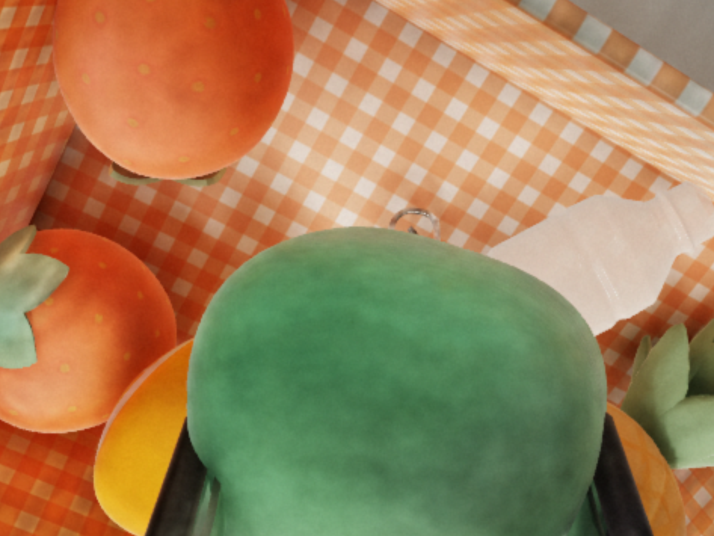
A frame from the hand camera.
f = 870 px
Figure out whether the orange-red toy fruit at x=67, y=317 or the point at x=323, y=482 is nearer the camera. -> the point at x=323, y=482
The green toy at x=450, y=420 — depth? -> 0.098 meters
Please compute the straight-line distance between the red toy fruit at x=162, y=5 and the green toy at x=450, y=420. -> 0.109 meters
